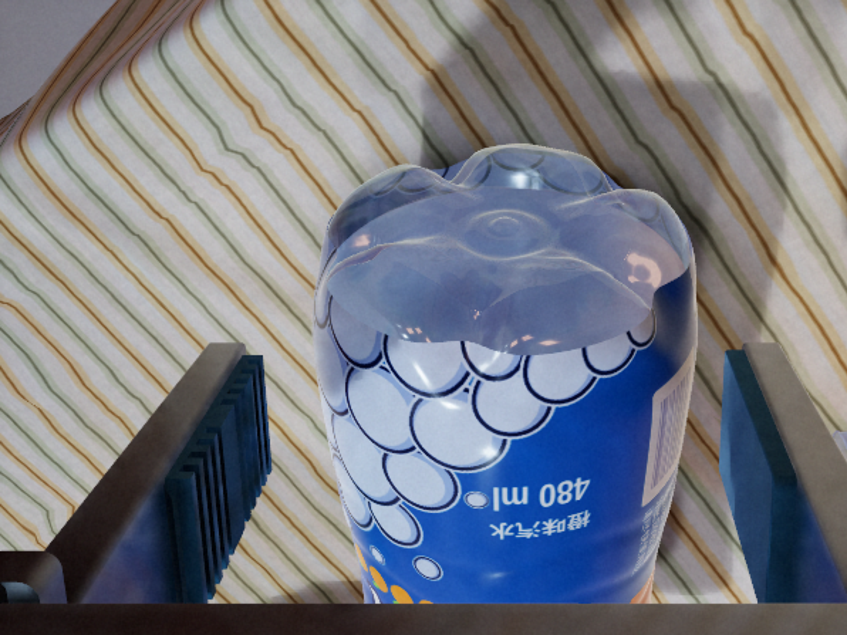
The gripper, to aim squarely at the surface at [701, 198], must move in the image up.
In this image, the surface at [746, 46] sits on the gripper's right.
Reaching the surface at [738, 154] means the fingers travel 4.4 cm to the right, 3.3 cm up and 4.3 cm forward.
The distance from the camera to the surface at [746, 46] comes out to 22.4 cm.
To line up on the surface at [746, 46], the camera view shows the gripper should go up.
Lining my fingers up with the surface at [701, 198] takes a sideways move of 3.8 cm to the right.
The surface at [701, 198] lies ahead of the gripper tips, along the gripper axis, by 4.7 cm.
